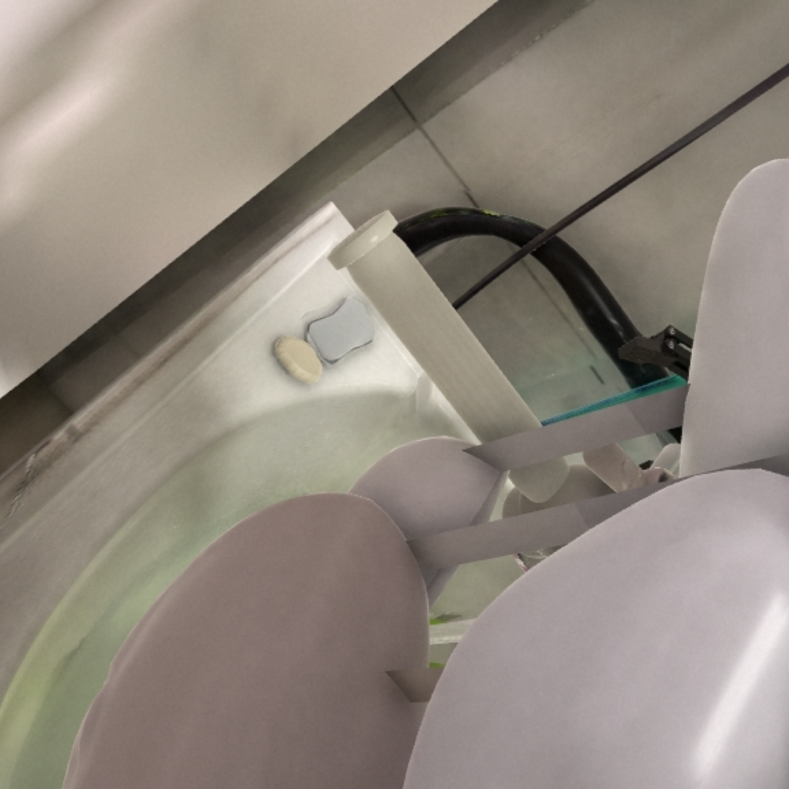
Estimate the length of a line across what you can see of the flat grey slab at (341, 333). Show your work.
Physical size ≈ 3.2 cm
Edges: (329, 315), (353, 350)
Size in the image = √((353 - 329)² + (350 - 315)²) = 42 px
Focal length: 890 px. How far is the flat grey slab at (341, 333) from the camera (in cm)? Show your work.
Distance from the camera = focal length · physical size / size in the image = 890 · 3.2 / 42 = 67.8 cm
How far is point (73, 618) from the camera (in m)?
0.551
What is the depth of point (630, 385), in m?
0.825
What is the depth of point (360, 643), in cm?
25.9
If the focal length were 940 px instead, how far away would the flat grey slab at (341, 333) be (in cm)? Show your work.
Distance from the camera = focal length · physical size / size in the image = 940 · 3.2 / 42 = 71.6 cm
